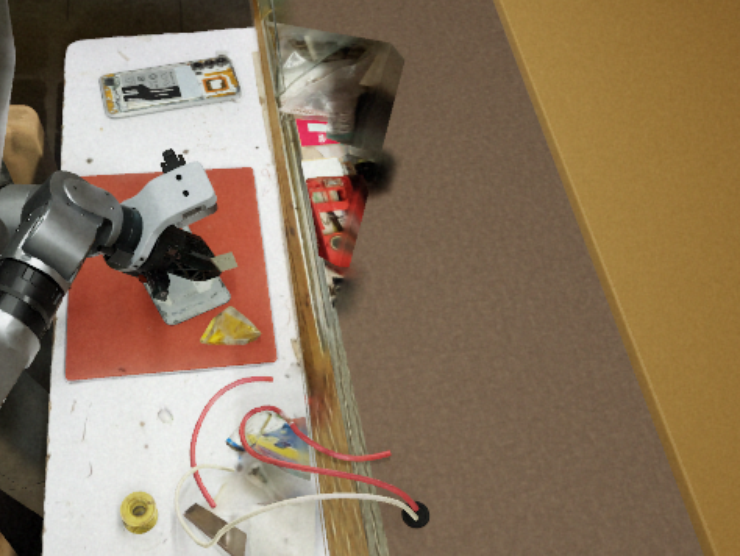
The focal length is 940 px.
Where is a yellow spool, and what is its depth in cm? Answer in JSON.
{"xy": [138, 505], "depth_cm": 81.4}
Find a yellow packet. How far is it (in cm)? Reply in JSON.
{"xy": [230, 324], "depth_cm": 93.2}
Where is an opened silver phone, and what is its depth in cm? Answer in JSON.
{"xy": [135, 97], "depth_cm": 113.5}
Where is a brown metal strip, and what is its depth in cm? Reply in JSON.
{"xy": [211, 527], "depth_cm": 80.7}
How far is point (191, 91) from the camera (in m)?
1.14
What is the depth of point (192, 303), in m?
0.95
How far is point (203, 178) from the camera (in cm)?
82.9
